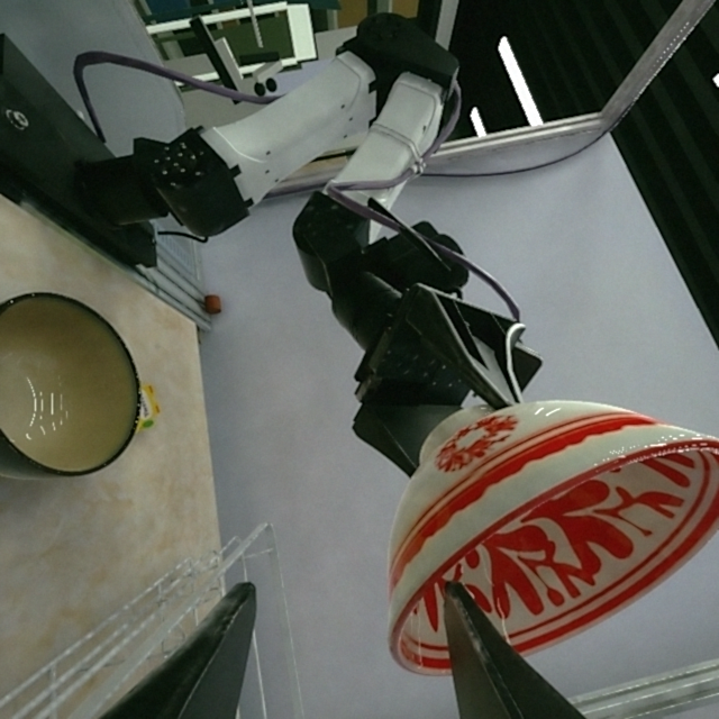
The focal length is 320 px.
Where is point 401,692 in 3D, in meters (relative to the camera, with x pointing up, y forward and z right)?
(-0.524, 0.507, 0.066)

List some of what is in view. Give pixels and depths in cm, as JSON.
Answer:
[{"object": "white dish rack", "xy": [98, 695], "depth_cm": 14.1}]

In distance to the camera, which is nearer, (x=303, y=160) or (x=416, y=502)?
(x=416, y=502)

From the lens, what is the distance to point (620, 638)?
1.702 feet

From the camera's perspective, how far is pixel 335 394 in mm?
613

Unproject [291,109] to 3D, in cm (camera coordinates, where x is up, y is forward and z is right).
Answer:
(26.6, 34.3, -7.2)

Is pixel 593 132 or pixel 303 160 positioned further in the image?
pixel 593 132

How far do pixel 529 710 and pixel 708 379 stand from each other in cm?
83.4

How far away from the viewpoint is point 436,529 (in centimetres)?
8.0

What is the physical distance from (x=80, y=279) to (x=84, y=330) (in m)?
0.119

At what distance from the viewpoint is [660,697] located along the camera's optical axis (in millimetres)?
473

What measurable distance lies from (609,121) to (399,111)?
685 millimetres

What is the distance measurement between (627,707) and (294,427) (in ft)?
2.137

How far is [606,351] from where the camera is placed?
2.050ft

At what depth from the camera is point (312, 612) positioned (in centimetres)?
53.3

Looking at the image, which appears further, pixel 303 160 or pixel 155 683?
pixel 303 160

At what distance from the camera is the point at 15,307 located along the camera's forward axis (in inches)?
8.13

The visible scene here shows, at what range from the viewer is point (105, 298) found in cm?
36.4
